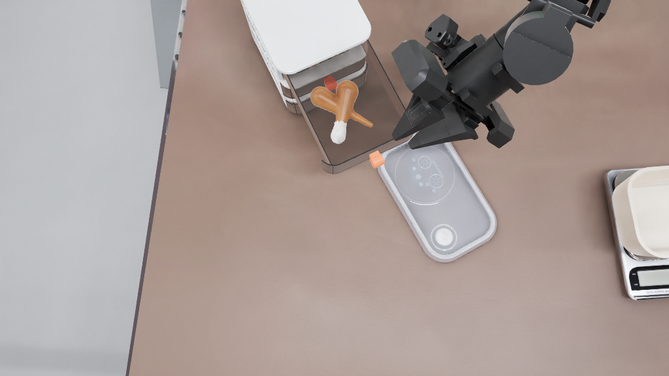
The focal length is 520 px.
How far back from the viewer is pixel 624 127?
80.5cm

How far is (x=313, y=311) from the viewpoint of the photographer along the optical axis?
75.1 centimetres

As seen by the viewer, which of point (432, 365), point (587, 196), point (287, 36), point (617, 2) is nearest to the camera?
point (287, 36)

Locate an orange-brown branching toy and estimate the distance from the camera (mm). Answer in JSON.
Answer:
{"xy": [345, 98], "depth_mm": 678}

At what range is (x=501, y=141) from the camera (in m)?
0.622

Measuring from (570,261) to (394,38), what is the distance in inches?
17.08

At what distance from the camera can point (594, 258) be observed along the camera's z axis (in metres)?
0.764

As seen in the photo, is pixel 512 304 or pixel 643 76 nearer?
pixel 512 304

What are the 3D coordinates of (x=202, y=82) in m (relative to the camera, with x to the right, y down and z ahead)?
(-0.208, -0.167, 0.826)

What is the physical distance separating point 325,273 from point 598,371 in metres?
0.406

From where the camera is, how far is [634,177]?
0.691 m

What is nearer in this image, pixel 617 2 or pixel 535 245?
pixel 535 245

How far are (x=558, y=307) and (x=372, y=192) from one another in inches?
12.39

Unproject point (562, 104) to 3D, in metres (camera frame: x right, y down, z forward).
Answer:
(0.354, -0.131, 0.814)

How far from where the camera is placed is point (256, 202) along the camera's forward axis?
78.5 centimetres

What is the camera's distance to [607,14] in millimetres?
845

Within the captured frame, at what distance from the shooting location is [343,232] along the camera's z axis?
77.5 centimetres

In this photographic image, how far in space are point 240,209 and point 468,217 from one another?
0.341 meters
